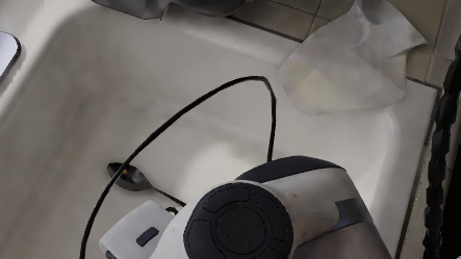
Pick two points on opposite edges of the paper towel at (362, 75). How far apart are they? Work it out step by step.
True size ≈ 12.8 cm
Edges: (318, 28), (390, 104)
Size in the image = sqrt((390 - 318)^2 + (104 - 28)^2) = 105 px
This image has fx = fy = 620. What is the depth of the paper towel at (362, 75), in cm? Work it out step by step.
Depth = focal length * true size / size in the image = 620 * 12.8 / 105 = 75.6 cm
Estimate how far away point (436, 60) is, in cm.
75.6
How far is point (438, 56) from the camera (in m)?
0.760
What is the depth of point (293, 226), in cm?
40.7
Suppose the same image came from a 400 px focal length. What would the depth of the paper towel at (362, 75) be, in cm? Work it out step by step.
Depth = focal length * true size / size in the image = 400 * 12.8 / 105 = 48.8 cm
